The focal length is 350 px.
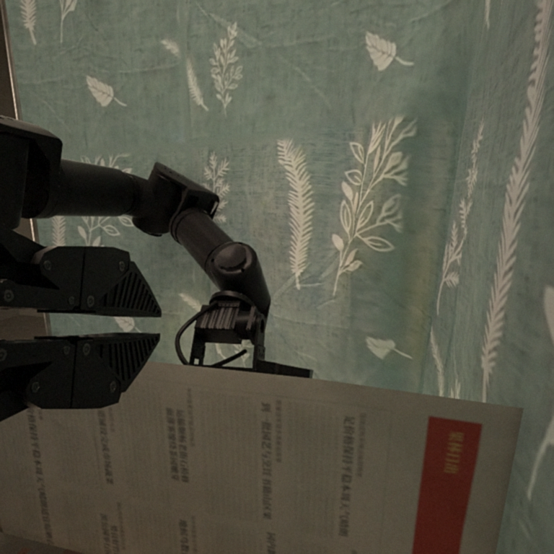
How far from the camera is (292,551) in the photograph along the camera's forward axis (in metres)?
0.256

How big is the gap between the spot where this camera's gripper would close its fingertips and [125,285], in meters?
0.047

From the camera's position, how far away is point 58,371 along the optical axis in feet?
0.386

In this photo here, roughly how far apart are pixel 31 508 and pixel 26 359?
314mm

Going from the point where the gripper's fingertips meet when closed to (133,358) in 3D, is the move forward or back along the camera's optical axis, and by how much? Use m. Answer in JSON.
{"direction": "back", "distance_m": 0.031}

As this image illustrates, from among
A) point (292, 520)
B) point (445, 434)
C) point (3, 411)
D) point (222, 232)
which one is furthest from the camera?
point (222, 232)

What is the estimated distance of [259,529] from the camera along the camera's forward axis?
0.259m

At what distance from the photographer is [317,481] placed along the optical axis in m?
0.239

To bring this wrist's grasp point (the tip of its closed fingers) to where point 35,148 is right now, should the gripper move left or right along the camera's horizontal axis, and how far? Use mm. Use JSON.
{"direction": "left", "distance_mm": 232}

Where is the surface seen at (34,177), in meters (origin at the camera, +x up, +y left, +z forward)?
(0.132, 0.320, 0.464)

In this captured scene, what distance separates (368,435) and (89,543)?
27.0 cm

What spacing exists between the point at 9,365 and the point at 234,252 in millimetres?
448

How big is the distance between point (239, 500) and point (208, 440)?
52 mm

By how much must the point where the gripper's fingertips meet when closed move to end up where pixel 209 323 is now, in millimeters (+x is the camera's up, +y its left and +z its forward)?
(-39, 15, 298)

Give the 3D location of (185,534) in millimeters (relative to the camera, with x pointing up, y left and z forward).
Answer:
(-203, 72, 277)

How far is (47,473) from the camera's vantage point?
299mm

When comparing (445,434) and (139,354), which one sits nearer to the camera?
(139,354)

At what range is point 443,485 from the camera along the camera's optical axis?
0.217 metres

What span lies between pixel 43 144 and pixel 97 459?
0.375m

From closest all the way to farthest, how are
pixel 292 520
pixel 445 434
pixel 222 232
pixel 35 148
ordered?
pixel 445 434 → pixel 292 520 → pixel 35 148 → pixel 222 232

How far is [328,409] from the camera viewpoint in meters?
0.226

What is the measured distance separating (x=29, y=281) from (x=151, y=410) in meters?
0.174

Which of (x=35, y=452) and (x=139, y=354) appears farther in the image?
(x=35, y=452)

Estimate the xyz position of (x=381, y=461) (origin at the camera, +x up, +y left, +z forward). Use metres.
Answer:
(-0.118, -0.067, 0.225)

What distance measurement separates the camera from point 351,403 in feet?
0.726

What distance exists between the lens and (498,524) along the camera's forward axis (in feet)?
0.699

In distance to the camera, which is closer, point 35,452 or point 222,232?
point 35,452
